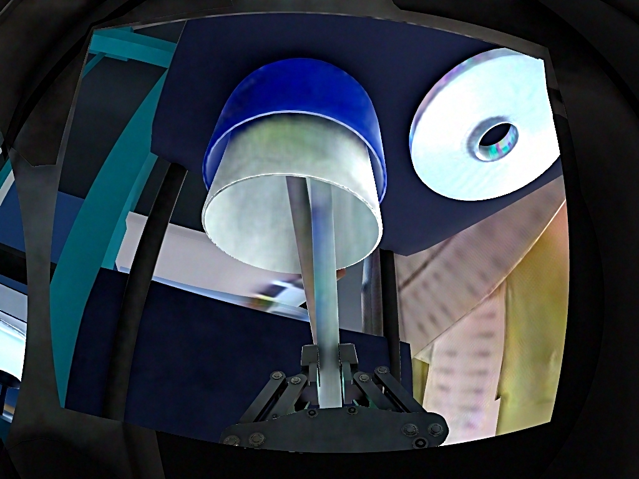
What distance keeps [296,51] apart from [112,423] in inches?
8.25

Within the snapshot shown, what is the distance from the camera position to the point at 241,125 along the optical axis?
16.4 cm

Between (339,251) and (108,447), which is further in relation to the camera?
(339,251)

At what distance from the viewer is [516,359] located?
49.5 centimetres

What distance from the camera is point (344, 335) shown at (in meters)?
0.313

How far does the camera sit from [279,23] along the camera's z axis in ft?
0.519

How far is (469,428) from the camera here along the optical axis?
51.8 cm

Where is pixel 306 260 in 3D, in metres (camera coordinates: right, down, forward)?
(-0.009, 0.013, 0.198)

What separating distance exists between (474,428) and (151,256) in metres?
0.659

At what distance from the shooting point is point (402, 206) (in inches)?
12.44

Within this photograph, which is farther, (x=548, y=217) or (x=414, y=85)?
(x=548, y=217)

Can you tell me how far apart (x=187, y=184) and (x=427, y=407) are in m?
1.021

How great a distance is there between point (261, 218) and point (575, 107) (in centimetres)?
21.9

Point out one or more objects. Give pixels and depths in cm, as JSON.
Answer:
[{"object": "blue round container", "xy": [251, 100], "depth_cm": 14.9}]

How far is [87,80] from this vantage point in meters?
0.619

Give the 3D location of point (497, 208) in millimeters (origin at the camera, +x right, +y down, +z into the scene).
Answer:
(202, -36, 311)

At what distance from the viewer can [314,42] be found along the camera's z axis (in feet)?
0.557

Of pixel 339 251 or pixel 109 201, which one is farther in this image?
pixel 109 201
